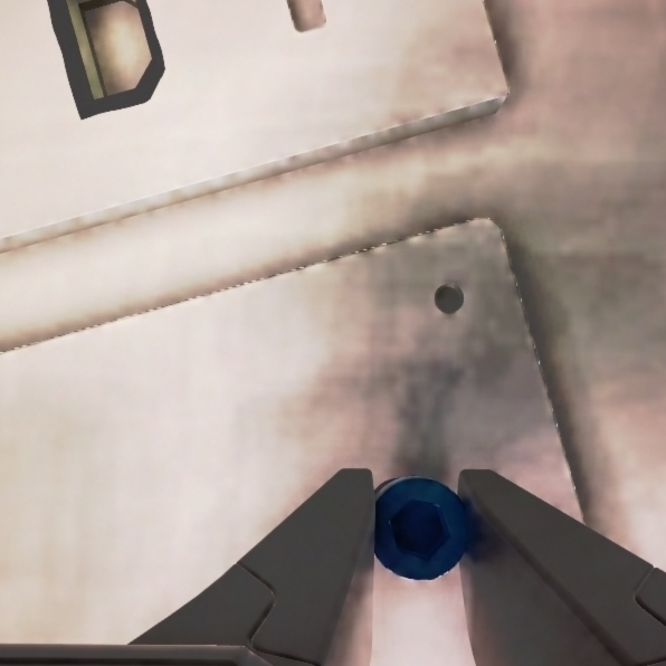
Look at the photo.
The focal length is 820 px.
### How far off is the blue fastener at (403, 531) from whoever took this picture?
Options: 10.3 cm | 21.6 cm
10.3 cm

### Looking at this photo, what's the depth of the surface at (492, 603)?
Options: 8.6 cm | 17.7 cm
8.6 cm

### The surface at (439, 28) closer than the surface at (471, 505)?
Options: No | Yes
No

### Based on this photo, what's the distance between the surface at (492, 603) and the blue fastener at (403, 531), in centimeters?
1.9 cm.

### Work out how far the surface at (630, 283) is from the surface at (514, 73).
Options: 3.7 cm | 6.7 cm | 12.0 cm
3.7 cm

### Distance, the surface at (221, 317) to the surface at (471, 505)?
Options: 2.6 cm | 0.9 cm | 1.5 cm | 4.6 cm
4.6 cm

